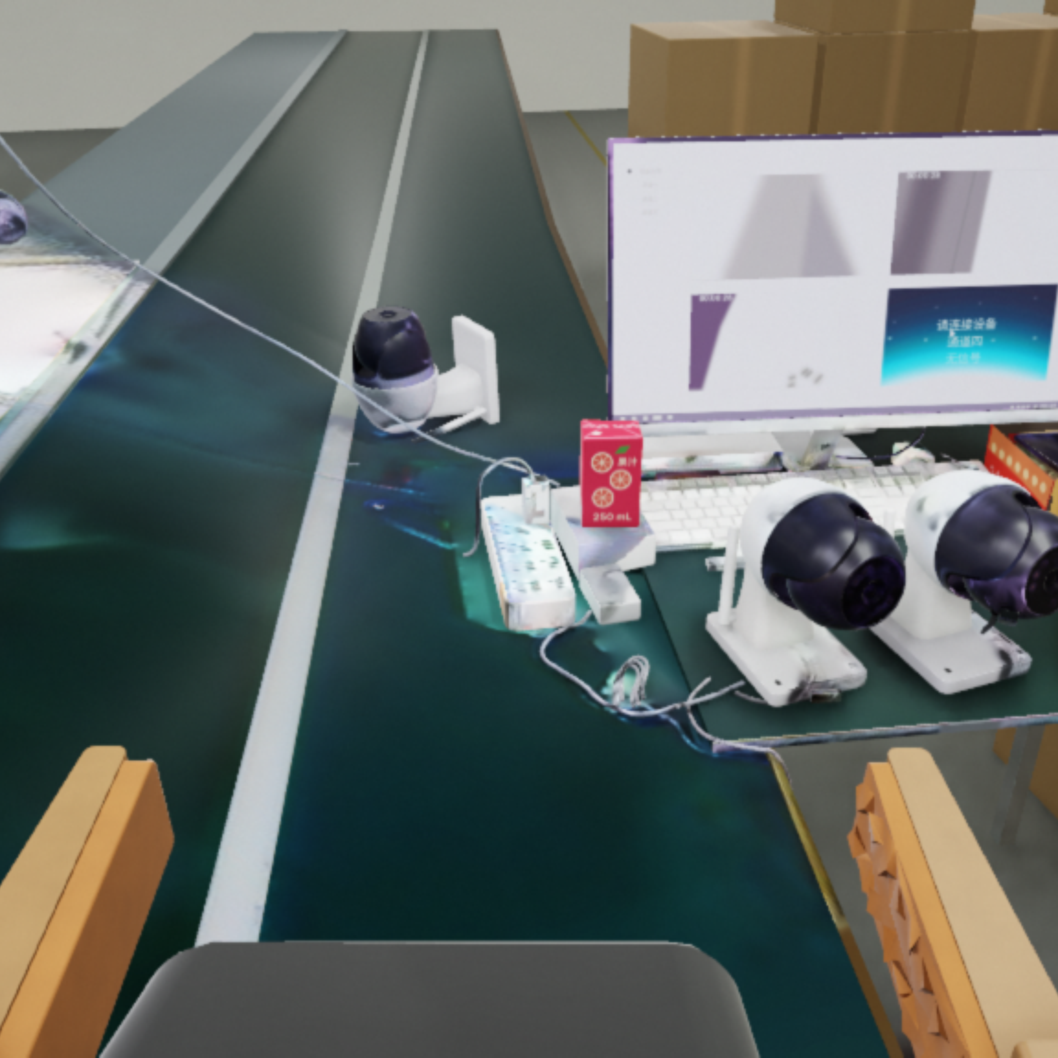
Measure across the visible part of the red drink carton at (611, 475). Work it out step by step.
Real size ≈ 11.8 cm
Edges: (611, 421), (611, 527)
Size in the image = 527 − 421 = 106 px
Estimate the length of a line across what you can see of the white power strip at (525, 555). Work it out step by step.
Real size ≈ 7.9 cm
Edges: (490, 564), (560, 548)
Size in the image = √((560 − 490)² + (564 − 548)²) = 72 px
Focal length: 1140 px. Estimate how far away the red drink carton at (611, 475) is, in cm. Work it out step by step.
Depth = focal length × real size ÷ size in the image = 1140 × 11.8 ÷ 106 = 126.9 cm
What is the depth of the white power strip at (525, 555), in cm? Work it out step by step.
Depth = focal length × real size ÷ size in the image = 1140 × 7.9 ÷ 72 = 125.1 cm
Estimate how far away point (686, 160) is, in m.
1.196
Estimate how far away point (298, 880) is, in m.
0.883
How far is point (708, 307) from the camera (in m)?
1.249
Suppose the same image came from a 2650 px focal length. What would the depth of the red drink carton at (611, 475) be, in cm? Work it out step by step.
Depth = focal length × real size ÷ size in the image = 2650 × 11.8 ÷ 106 = 295.0 cm
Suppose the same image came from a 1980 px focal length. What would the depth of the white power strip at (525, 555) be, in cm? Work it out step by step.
Depth = focal length × real size ÷ size in the image = 1980 × 7.9 ÷ 72 = 217.2 cm
